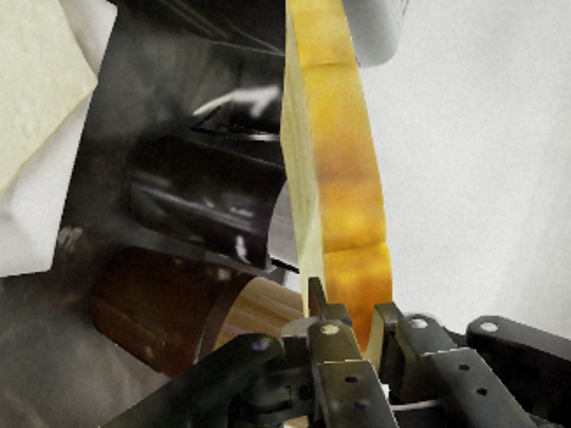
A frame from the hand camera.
Would the brown container at (169, 330) remain out ahead of the end effector after it moves 37 centimeters forward? Return a boolean. false
Which way and how far, horizontally and vertically, to line the fingers up with the brown container at (169, 330)? 9.1 centimeters to the left, then 10.5 centimeters down
how far do the fingers have to go forward to get to the dark jar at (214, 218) 21.9 centimeters
Work out how far left or right the dark jar is from the claw. 5.7 centimeters to the left
